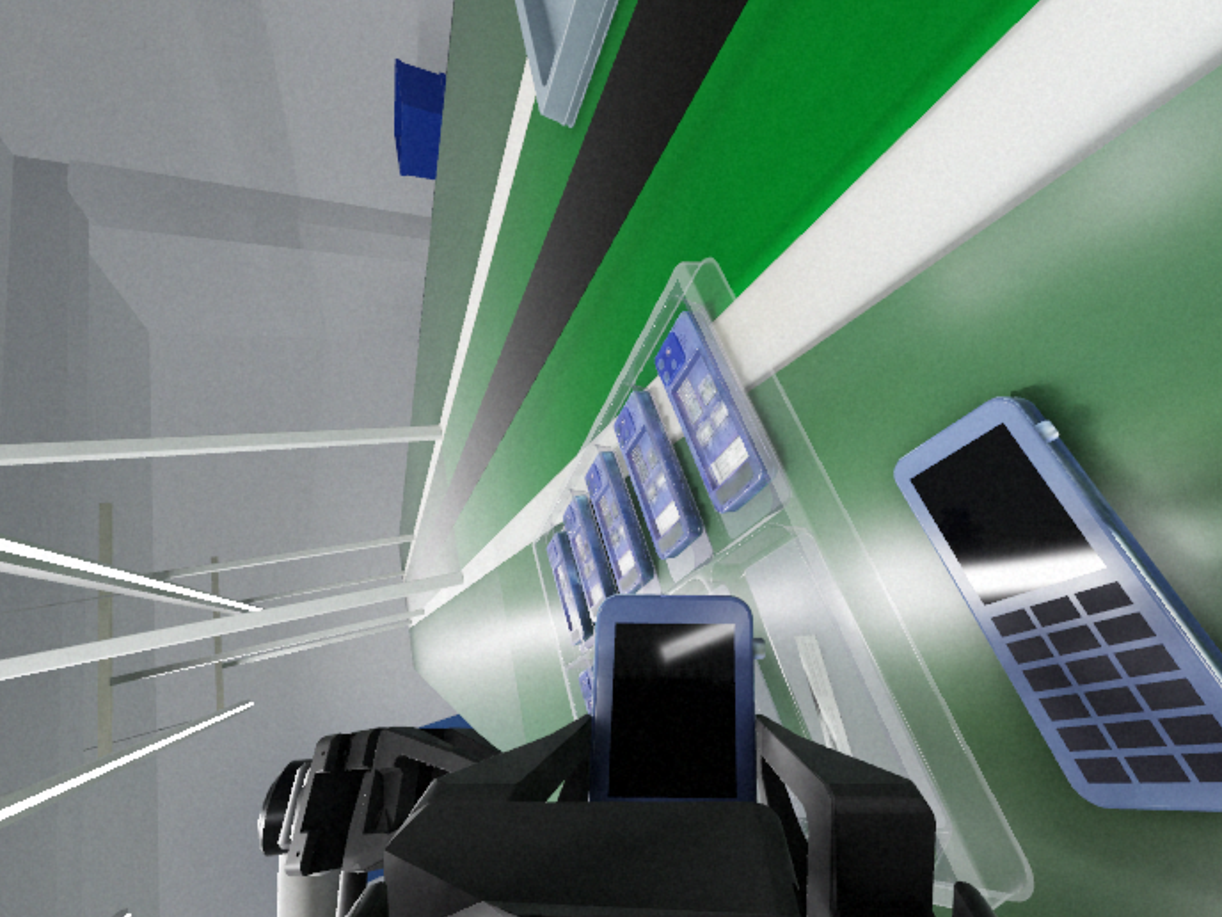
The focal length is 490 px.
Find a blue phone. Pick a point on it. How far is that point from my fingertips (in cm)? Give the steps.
Where the fingertips would meet: at (674, 731), depth ≈ 16.9 cm
Blue phone: at (1079, 589), depth ≈ 15.4 cm
Ahead = object depth − fingertip depth = 15.4 − 16.9 = -1.5 cm
Right of the fingertips ≈ 12.8 cm
Down from the fingertips ≈ -5.3 cm
Total distance = √(ahead² + right² + down²) = √((-1.5)² + 12.8² + (-5.3)²) = 13.9 cm
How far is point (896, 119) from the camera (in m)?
0.205
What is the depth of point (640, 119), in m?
0.372
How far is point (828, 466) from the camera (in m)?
0.251
